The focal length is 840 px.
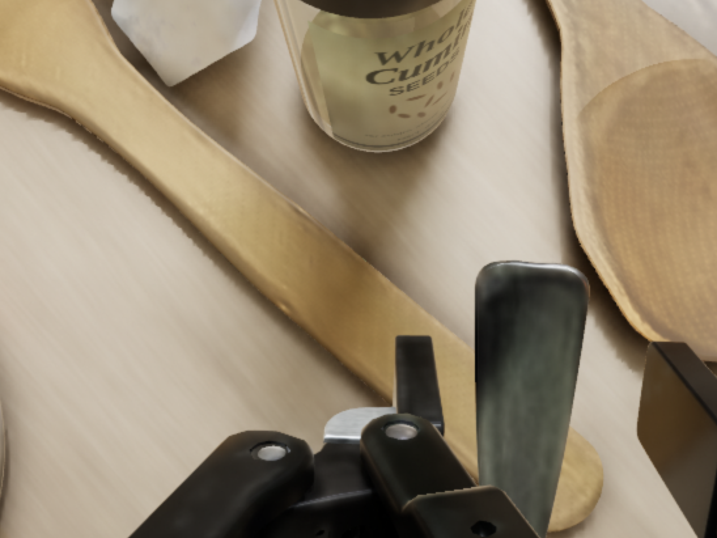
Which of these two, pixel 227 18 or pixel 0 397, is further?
pixel 0 397

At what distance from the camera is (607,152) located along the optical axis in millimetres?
238

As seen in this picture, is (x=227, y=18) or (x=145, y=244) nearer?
(x=227, y=18)

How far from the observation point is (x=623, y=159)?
0.239m

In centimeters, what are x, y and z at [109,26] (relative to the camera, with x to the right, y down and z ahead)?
(-7.4, -7.2, 25.3)

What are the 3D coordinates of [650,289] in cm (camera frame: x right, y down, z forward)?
(8.0, 0.6, 23.2)

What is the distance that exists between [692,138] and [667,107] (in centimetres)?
1.1

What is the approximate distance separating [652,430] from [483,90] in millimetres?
123

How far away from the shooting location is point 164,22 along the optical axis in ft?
0.776

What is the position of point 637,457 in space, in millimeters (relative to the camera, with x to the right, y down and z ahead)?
(78, 53, 235)

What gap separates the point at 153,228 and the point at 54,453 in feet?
0.228

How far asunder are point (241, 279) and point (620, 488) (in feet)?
0.399

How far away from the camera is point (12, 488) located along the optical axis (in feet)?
0.776

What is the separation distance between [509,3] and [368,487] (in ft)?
0.586

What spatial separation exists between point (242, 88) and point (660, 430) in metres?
0.154

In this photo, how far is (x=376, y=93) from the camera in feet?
0.642

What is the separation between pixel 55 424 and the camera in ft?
0.783

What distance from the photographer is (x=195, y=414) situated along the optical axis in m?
0.238

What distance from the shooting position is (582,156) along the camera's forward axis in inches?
9.29

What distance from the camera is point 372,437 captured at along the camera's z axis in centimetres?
11.9
